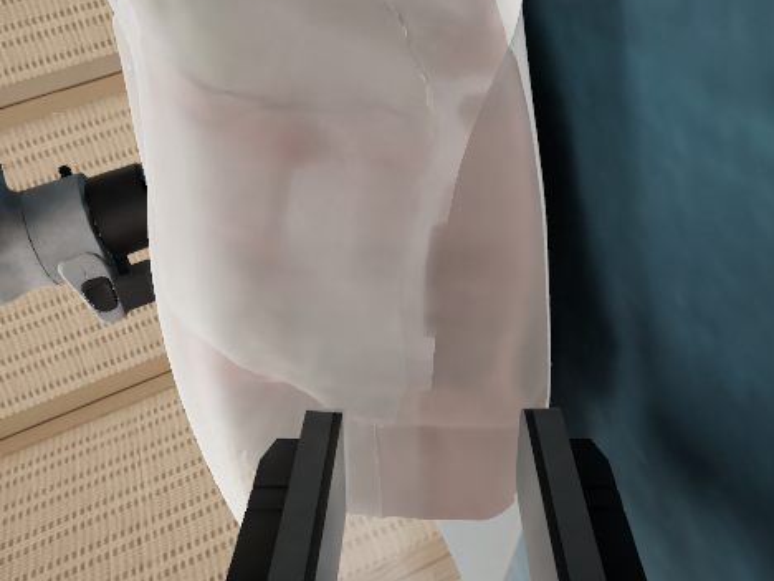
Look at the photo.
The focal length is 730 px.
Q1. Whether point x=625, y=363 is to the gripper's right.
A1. yes

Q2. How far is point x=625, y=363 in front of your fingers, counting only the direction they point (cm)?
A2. around 1.5 cm

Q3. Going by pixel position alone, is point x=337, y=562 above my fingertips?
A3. no

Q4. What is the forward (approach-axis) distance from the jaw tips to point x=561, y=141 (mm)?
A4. around 28 mm

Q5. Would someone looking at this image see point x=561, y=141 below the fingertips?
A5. no

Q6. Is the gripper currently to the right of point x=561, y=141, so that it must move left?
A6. no

